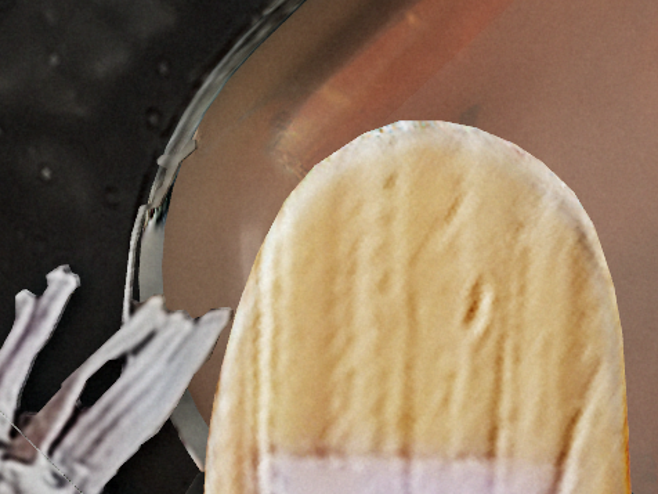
Operator: Report the depth value at the spot at [250, 479].
Robot: It's about 9.2 cm away.
Operator: Please tell me the depth of the spot at [161, 105] as seen from the camera.
Robot: Somewhere near 15.4 cm.
Operator: Guess how far the spot at [329, 191] is from the lens.
Robot: Close to 8.7 cm.
Operator: For this image, determine the depth of the spot at [463, 130].
Robot: Its depth is about 8.7 cm.
Operator: what is distance of the spot at [532, 389] to the camera
Robot: The spot at [532, 389] sits about 8.9 cm away.
